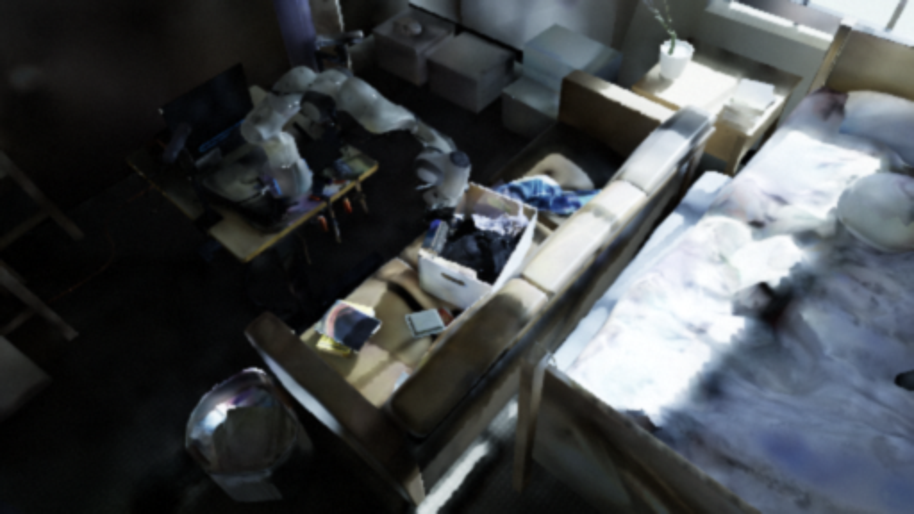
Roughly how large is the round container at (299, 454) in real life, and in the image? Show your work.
True size: about 53.0 cm
Opposite edges: (205, 392), (301, 488)
Size in pixels = sqrt((301 - 205)^2 + (488 - 392)^2) = 136 px
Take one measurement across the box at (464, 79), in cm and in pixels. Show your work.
True size: about 46.4 cm
Opposite edges: (453, 102), (484, 39)
Size in pixels = sqrt((484 - 453)^2 + (102 - 39)^2) = 70 px
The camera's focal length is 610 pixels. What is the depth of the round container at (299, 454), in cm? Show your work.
Distance from the camera = focal length * true size / size in pixels = 610 * 53.0 / 136 = 237.7 cm
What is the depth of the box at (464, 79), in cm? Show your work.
Distance from the camera = focal length * true size / size in pixels = 610 * 46.4 / 70 = 404.3 cm
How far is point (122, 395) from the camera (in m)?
2.702
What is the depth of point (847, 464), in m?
1.612
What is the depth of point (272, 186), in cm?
233.1
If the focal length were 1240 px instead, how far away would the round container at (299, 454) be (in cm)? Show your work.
Distance from the camera = focal length * true size / size in pixels = 1240 * 53.0 / 136 = 483.2 cm
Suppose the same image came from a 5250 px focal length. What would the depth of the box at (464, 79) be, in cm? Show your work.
Distance from the camera = focal length * true size / size in pixels = 5250 * 46.4 / 70 = 3480.0 cm
